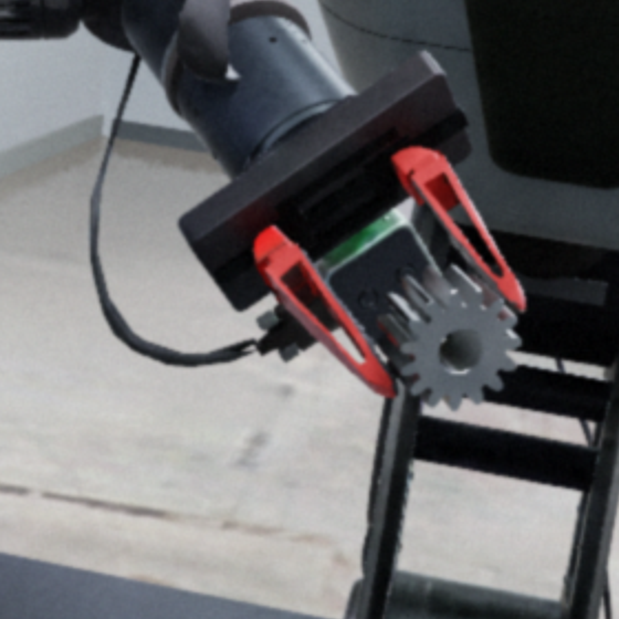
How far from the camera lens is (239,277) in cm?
56.8

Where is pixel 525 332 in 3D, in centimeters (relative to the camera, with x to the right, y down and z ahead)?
(15.1, 1.6, 109.9)

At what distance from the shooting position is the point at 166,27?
0.596m

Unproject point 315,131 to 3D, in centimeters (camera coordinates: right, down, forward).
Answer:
(0.2, -6.2, 54.8)

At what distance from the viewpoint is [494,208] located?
0.999 meters

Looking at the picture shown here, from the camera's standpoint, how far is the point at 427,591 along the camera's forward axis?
1155 mm

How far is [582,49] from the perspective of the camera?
2.827 feet

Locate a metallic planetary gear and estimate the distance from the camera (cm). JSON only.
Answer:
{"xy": [412, 359], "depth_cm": 50.5}

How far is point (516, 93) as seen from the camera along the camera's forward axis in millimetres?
903

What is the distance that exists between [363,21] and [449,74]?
60 mm

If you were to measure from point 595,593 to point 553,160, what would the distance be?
32.9 centimetres

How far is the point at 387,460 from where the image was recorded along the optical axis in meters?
1.104

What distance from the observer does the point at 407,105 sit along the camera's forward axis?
0.547 metres
